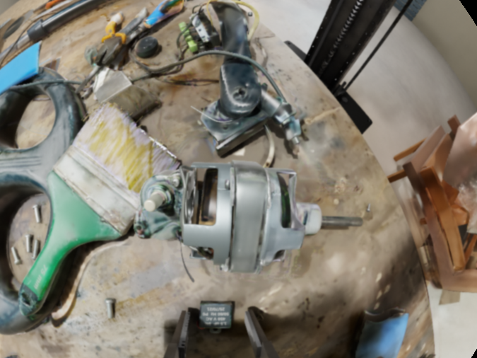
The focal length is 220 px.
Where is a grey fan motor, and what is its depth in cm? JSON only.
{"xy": [254, 201], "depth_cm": 11.9}
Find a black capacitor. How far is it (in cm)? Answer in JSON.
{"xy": [210, 319], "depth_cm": 16.6}
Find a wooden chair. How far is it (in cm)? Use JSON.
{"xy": [446, 158], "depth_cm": 48.2}
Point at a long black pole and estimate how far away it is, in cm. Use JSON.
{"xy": [68, 11], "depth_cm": 27.1}
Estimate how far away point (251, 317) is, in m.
0.15
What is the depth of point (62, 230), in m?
0.16
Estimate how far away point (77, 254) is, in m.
0.19
